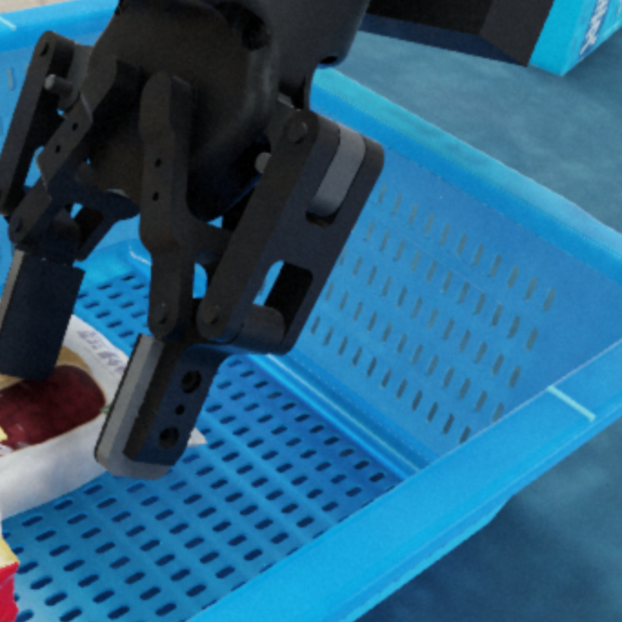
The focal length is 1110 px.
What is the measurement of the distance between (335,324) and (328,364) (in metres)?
0.016

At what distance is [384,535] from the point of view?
9.09 inches

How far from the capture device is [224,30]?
287 mm

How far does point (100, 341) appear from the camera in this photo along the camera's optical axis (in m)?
0.379

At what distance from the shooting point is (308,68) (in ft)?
0.943

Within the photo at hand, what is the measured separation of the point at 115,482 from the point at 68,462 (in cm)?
3.3

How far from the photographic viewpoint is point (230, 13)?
284mm

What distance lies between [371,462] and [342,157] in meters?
0.162

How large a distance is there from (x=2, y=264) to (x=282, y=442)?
13.3cm

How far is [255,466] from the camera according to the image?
0.385 metres

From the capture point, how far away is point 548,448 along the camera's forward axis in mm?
263

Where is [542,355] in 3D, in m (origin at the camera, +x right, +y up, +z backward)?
(0.075, -0.014, -0.363)

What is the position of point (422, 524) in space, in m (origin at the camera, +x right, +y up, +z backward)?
(0.024, -0.045, -0.235)

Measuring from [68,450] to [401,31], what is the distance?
0.166 m

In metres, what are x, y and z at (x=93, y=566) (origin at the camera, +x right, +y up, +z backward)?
(-0.067, -0.079, -0.338)

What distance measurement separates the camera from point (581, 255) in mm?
348

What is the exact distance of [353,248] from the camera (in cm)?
41.1

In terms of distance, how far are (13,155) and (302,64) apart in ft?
0.360
